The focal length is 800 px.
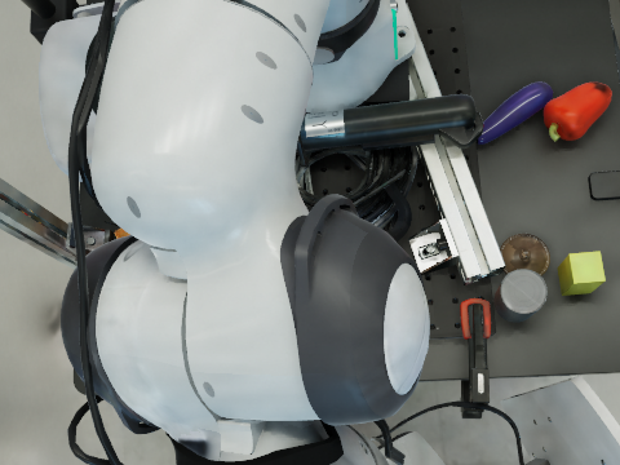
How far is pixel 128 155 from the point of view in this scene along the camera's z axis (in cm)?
37.4

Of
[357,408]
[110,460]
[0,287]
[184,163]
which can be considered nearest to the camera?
[184,163]

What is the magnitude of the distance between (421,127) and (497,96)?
0.457 feet

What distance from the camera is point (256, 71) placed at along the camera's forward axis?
38.9 centimetres

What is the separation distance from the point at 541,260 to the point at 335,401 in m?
0.489

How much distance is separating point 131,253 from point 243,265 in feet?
0.302

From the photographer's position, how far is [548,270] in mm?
830

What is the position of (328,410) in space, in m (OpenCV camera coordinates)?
(0.009, 0.088, 0.399)

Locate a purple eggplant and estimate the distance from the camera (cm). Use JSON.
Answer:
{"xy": [505, 122], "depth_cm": 85.2}

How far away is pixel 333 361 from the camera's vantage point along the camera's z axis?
1.257ft

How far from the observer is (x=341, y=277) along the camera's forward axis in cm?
38.6

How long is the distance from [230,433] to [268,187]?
0.469 feet

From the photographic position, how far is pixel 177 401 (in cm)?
43.9

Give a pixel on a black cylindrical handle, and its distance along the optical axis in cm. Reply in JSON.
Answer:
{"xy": [416, 128], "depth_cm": 79.6}

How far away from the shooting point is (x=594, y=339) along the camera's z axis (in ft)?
2.652

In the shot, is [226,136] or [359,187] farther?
[359,187]

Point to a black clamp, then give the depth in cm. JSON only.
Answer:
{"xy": [470, 392], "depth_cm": 78.2}

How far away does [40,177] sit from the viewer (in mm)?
1697

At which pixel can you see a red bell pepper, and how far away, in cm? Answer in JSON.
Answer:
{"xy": [566, 115], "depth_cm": 81.8}

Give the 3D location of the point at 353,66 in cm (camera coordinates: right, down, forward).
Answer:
(4.1, -15.9, 76.8)

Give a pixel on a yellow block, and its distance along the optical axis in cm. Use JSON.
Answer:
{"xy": [574, 274], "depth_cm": 76.6}

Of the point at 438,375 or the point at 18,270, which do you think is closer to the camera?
the point at 438,375

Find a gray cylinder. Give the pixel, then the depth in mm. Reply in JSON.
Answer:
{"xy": [513, 293], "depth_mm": 766}
